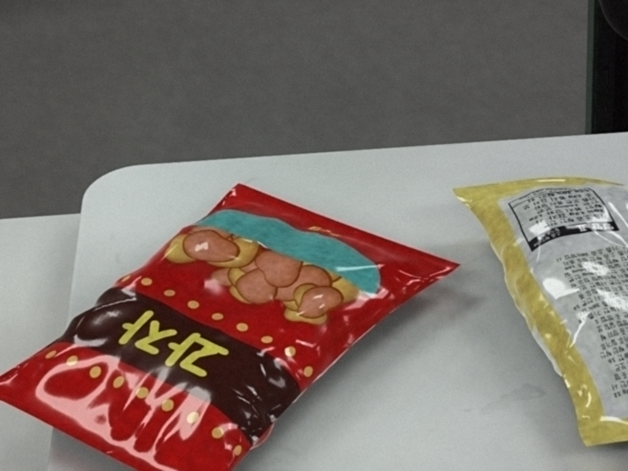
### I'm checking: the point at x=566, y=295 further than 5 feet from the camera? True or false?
False

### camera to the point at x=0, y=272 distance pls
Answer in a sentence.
The depth at the point at x=0, y=272 is 4.4 feet.

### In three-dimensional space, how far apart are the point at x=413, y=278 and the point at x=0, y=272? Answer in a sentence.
The point at x=0, y=272 lies at a distance from the point at x=413, y=278 of about 1.0 feet.

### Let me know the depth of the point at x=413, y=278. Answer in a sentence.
From where the picture was taken, the point at x=413, y=278 is about 4.0 feet away.

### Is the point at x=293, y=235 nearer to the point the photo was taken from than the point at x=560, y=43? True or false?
True

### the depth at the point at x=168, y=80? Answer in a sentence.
The depth of the point at x=168, y=80 is 9.7 feet.

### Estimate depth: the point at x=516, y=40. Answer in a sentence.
In this image, the depth of the point at x=516, y=40 is roughly 9.9 feet.

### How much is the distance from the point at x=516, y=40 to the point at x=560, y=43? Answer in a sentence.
The direct distance between the point at x=516, y=40 and the point at x=560, y=43 works out to 0.2 feet.

